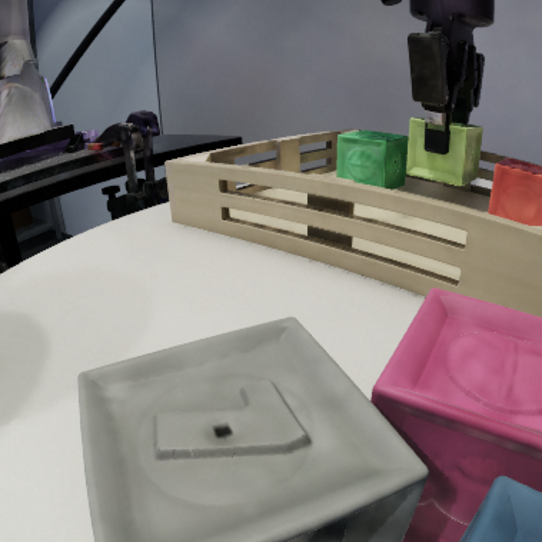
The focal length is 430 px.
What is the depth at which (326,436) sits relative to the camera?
73mm

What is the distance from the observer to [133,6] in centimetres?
161.0

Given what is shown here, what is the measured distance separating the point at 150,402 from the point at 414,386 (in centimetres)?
5.6

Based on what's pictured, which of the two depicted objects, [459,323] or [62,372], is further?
[62,372]

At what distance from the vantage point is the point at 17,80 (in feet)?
1.544

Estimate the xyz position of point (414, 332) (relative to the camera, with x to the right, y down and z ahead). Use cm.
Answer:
(3.4, 1.4, 10.0)

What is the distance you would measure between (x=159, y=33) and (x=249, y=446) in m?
1.879

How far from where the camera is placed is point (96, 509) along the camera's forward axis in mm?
56

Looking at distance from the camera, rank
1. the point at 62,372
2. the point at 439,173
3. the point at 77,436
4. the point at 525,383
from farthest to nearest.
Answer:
1. the point at 439,173
2. the point at 62,372
3. the point at 77,436
4. the point at 525,383

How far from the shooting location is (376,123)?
3.894 ft

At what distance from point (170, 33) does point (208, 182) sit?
5.134 feet

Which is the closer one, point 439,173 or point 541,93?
point 439,173

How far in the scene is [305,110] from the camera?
1.321 meters

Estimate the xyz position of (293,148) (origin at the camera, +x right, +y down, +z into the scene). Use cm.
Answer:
(2.3, -12.6, 43.3)

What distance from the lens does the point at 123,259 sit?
11.45 inches

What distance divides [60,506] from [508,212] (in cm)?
36.8

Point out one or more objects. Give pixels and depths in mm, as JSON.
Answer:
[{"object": "grey cube", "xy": [282, 484], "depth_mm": 64}, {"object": "yellow-green cube", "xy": [418, 162], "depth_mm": 376}]

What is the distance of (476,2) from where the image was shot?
285 millimetres
